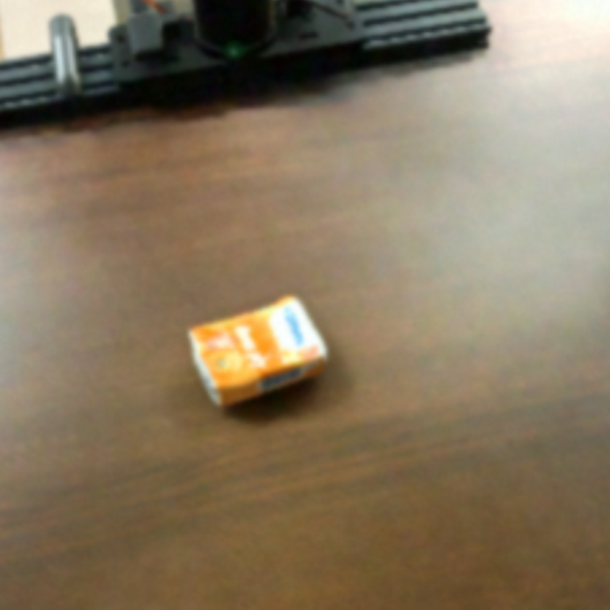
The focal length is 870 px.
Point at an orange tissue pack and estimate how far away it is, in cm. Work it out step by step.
Location: (244, 368)
Opposite edges: (200, 370), (315, 331)
Apparent size = sqrt((315 - 200)^2 + (370 - 331)^2) = 121 px
Actual size ≈ 7.6 cm
Distance = focal length * actual size / apparent size = 870 * 7.6 / 121 = 54.6 cm
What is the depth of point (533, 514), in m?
0.498
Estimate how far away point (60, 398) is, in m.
0.559
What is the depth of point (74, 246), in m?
0.626
